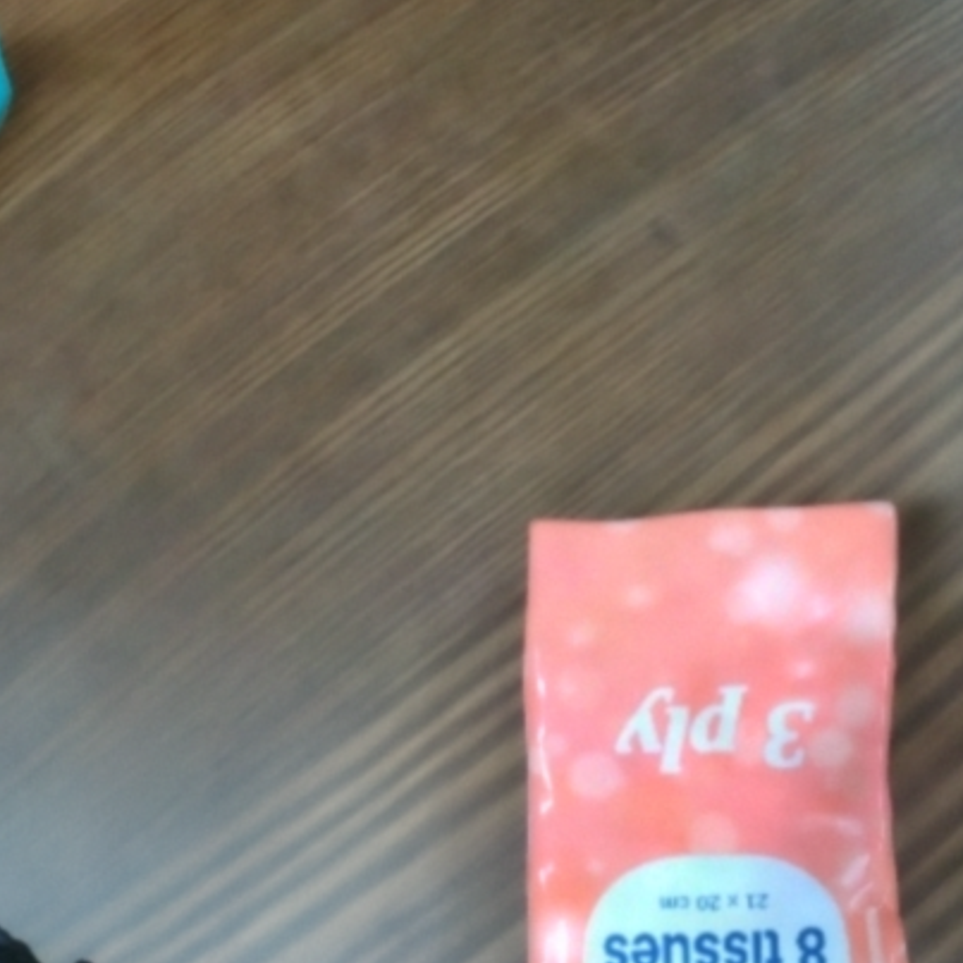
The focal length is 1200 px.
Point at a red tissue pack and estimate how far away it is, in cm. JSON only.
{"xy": [737, 871], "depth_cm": 16.4}
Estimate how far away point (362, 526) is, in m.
0.20
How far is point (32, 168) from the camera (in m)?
0.22
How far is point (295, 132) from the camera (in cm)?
22.0
